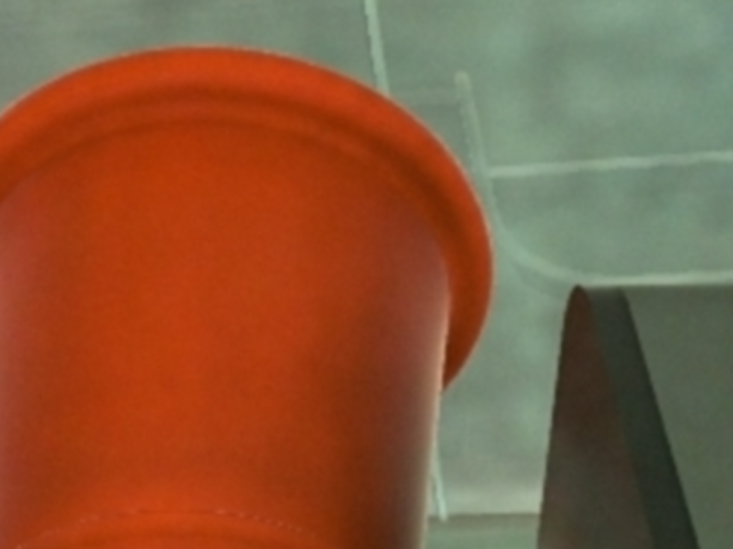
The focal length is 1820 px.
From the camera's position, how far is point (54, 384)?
0.083m

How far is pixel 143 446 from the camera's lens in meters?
0.078

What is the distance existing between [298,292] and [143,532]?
0.052 ft

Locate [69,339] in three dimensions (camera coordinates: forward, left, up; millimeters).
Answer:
(84, 14, -3)

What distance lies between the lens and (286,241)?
87 millimetres

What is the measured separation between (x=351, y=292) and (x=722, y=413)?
23 millimetres

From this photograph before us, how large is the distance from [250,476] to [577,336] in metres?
0.015

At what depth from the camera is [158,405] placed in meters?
0.080

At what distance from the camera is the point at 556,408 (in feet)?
0.277

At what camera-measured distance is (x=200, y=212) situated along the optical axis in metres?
0.087

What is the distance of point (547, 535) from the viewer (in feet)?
0.286

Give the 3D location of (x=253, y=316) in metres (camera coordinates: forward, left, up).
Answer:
(0.084, 0.005, -0.002)

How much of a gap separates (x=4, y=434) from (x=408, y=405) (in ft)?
0.063

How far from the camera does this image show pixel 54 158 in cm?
9.3

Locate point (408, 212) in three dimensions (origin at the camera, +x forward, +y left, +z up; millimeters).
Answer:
(95, -2, 3)

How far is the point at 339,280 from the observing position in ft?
0.287

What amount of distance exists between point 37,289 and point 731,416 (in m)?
0.035
